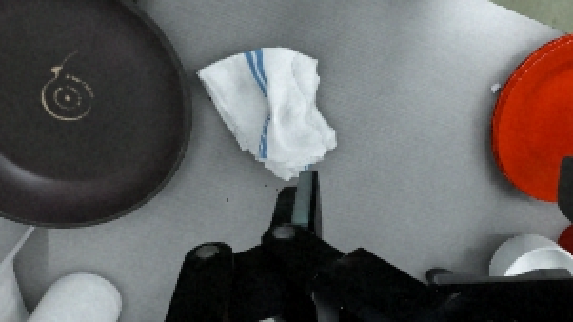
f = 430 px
The width across the white blue striped towel near (288, 130) works out to 0.136m.
